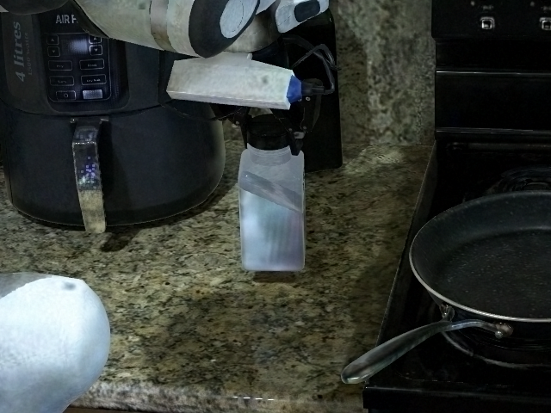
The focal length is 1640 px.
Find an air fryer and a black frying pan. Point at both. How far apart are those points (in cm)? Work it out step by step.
Air fryer: pixel (126, 178), depth ≈ 204.2 cm
Black frying pan: pixel (474, 272), depth ≈ 181.0 cm
Offset in the image plane ≈ 41.9 cm
Depth offset = 204.2 − 181.0 = 23.2 cm
Straight-line distance = √(offset in the image plane² + depth offset²) = √(41.9² + 23.2²) = 47.9 cm
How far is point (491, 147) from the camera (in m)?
2.10
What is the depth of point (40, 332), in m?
1.30
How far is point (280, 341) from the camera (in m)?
1.84
